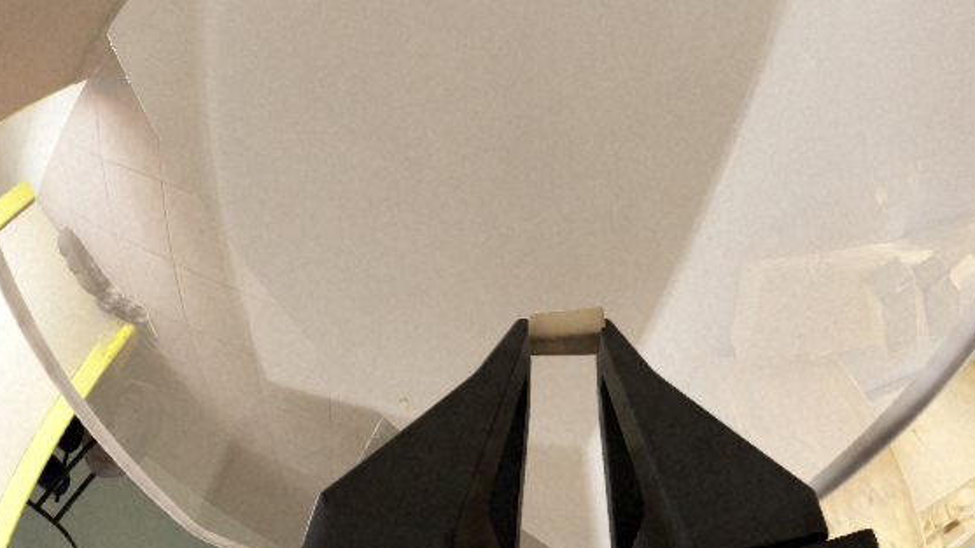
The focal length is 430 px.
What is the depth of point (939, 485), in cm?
13.9
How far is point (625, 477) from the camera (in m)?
0.09
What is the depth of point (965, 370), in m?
0.18
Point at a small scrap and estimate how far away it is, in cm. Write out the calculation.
Position in the image: (554, 326)
Opposite edges: (566, 310), (566, 355)
Size in the image = 355 − 310 = 45 px
True size ≈ 1.2 cm
Distance = focal length × true size / size in the image = 430 × 1.2 / 45 = 11.5 cm
